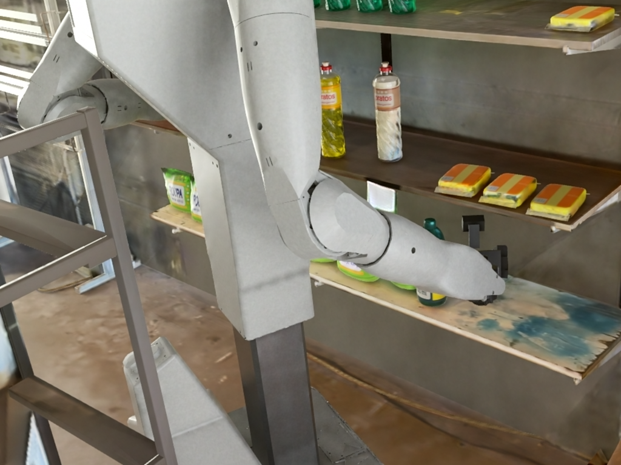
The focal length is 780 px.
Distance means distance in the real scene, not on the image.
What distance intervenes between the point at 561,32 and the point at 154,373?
93.8 centimetres

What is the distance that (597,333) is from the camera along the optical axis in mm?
1761

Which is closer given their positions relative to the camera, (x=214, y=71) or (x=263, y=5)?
(x=263, y=5)

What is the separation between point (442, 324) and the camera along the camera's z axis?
186.1 centimetres

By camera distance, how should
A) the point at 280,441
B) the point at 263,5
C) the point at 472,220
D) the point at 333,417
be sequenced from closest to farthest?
the point at 263,5 < the point at 472,220 < the point at 280,441 < the point at 333,417

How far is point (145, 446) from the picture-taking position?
1.37 meters

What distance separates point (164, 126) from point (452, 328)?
1.07 meters

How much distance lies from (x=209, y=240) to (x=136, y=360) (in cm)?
38.9

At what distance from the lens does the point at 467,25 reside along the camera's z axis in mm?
1554

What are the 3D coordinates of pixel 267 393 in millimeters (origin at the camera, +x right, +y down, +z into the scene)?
(-92, 342, 1660)

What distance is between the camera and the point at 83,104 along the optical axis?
4.977 ft

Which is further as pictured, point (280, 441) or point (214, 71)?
point (280, 441)

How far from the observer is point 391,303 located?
196.0 centimetres

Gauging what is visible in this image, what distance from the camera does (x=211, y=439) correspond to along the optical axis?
63.65 inches

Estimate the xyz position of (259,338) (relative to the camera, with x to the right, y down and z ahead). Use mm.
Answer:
(-105, 217, 1599)

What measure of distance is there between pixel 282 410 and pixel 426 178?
0.61m

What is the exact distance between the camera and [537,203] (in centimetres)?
155.4
